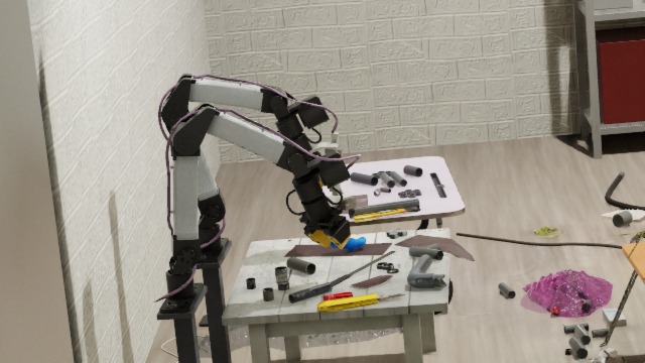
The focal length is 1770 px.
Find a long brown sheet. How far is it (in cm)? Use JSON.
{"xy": [313, 250], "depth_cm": 444.3}
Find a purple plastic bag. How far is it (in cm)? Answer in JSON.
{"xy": [541, 296], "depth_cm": 486.4}
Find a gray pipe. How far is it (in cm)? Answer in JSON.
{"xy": [423, 281], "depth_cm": 402.5}
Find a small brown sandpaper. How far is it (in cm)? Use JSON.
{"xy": [375, 282], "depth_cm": 410.0}
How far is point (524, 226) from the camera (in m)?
5.679
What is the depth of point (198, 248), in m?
4.025
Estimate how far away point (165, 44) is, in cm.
565.1
